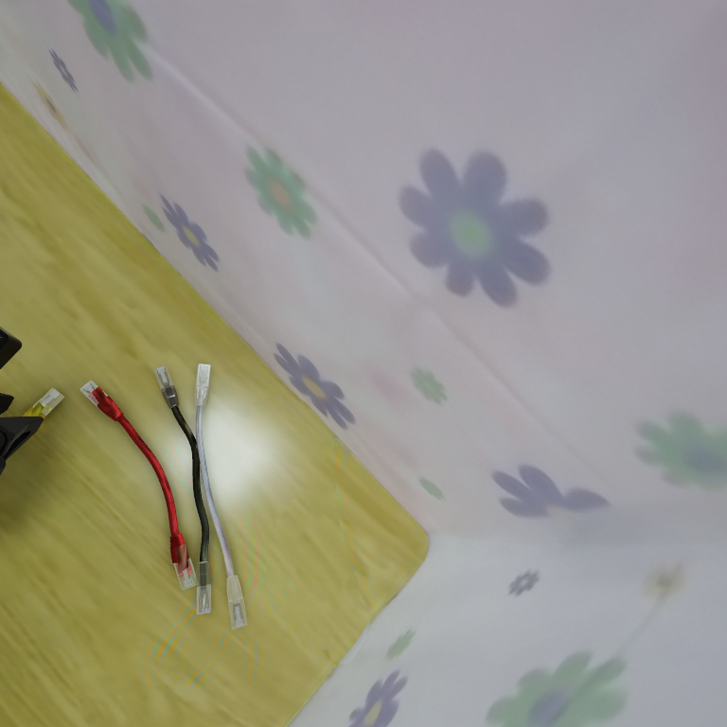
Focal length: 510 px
**Give me the depth of the black network cable located at (194, 474).**
46.5 centimeters

**Judging from the image, how far is the red network cable located at (142, 447) from the black network cable located at (194, 474)?**
5.2 centimeters

**distance camera the red network cable located at (142, 447)**
45.9 centimeters

**Estimate depth: the light grey network cable located at (217, 522).**
45.9 centimeters

**What is the distance between the camera and the point at (207, 540)?**
45.0 centimeters

**Where along the depth axis is the point at (159, 478), counting from the camera?**
45.6 centimeters

